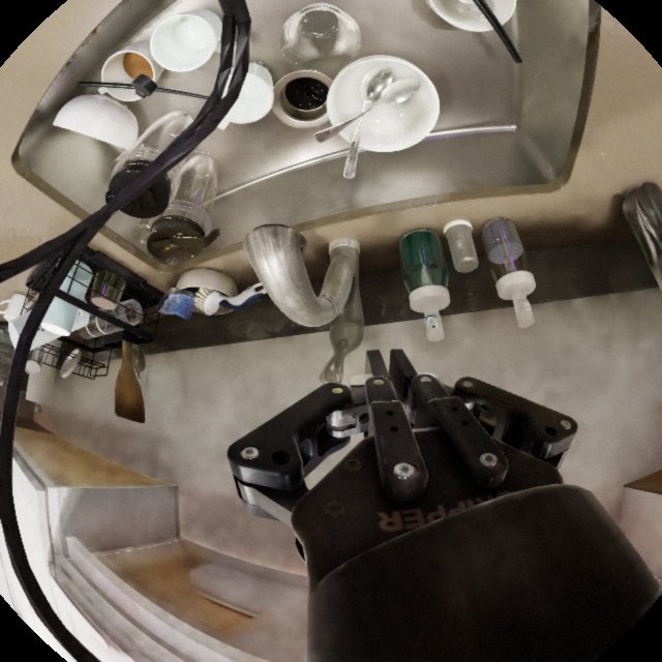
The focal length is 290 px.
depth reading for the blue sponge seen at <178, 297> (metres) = 0.487
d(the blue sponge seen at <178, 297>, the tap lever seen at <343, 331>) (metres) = 0.324
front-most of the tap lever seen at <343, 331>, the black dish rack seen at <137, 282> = tap lever
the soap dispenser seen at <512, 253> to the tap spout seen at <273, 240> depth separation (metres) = 0.134
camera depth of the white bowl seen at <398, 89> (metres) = 0.304
